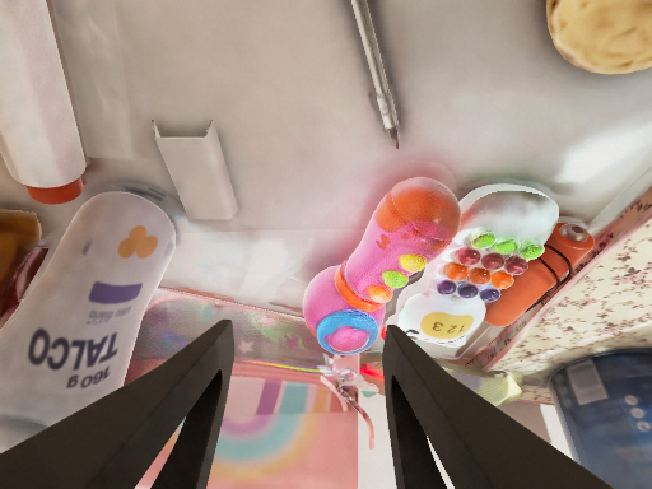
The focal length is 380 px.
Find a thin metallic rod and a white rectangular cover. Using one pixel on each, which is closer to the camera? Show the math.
Thin metallic rod: pixel (392, 124), depth ~ 19.9 cm
White rectangular cover: pixel (205, 200), depth ~ 24.6 cm
Depths: 19.9 < 24.6
Closer to the camera: thin metallic rod
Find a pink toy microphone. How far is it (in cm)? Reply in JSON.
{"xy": [391, 237], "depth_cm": 21.7}
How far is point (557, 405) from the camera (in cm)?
39.0
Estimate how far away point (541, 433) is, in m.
0.467
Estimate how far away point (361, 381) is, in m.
0.302
